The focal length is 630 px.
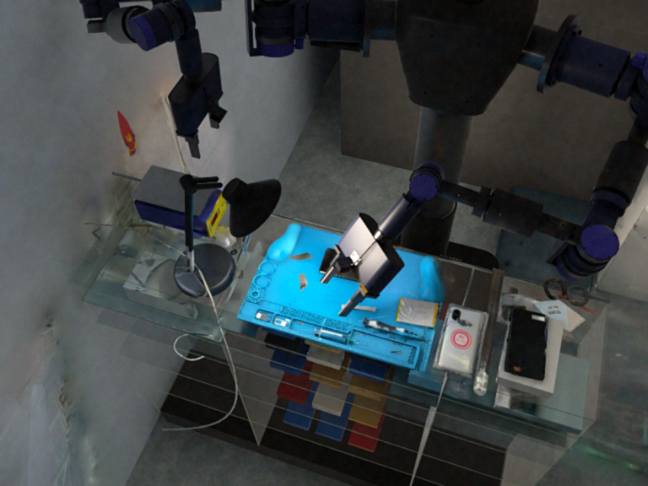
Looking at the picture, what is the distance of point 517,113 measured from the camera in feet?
9.198

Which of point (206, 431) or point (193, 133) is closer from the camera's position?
point (193, 133)

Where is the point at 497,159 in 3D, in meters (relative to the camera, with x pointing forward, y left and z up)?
(3.061, -0.845, 0.409)

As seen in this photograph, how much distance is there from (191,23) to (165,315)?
0.850 m

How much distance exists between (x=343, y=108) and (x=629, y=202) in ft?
6.603

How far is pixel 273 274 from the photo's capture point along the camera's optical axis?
1.525 meters

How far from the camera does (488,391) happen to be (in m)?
1.453

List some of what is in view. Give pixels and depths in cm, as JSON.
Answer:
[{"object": "black phone panel", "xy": [522, 350], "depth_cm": 134.9}, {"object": "white box", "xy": [555, 337], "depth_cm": 137.3}, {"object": "blue silicone repair mat", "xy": [269, 296], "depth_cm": 149.0}, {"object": "white phone back shell", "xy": [461, 358], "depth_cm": 137.6}, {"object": "clear bag", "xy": [468, 376], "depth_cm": 135.7}]

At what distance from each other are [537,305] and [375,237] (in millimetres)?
459

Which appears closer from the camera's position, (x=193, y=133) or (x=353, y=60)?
(x=193, y=133)

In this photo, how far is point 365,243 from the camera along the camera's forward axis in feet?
4.186

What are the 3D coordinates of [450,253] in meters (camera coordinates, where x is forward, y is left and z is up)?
(2.537, -0.509, -0.043)

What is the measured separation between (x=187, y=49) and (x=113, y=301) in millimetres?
837

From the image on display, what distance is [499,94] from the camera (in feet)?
9.044

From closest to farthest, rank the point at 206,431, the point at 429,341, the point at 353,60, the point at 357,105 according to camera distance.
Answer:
the point at 429,341
the point at 206,431
the point at 353,60
the point at 357,105

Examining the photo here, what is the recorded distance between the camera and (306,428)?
2.095 metres

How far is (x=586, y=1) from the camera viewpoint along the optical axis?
2.445 m

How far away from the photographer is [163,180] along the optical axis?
1578mm
